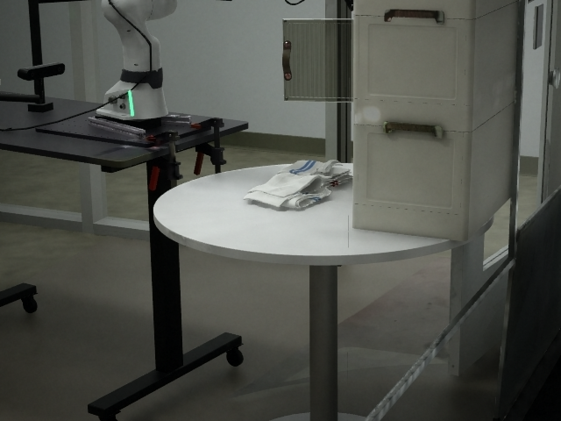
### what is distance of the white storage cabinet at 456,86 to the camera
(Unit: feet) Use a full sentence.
The estimated depth of the white storage cabinet at 456,86 from the camera is 9 ft.

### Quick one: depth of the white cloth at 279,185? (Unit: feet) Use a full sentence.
In camera coordinates, the white cloth at 279,185 has a depth of 11 ft.

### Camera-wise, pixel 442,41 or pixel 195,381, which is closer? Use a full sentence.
Of pixel 442,41 and pixel 195,381, nearest the camera position is pixel 442,41.

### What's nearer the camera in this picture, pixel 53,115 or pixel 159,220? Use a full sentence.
For pixel 53,115 versus pixel 159,220, closer to the camera is pixel 159,220.

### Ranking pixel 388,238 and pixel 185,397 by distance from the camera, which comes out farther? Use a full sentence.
From the camera's viewpoint, the farther of pixel 388,238 and pixel 185,397 is pixel 185,397.

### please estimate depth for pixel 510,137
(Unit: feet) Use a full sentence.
Looking through the camera, pixel 510,137 is about 11 ft away.

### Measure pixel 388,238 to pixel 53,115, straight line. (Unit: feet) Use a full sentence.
The actual distance between pixel 388,238 and pixel 53,115 is close to 5 ft.

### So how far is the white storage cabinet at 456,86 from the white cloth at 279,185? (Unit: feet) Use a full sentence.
A straight line from the white storage cabinet at 456,86 to the white cloth at 279,185 would be 2 ft long.

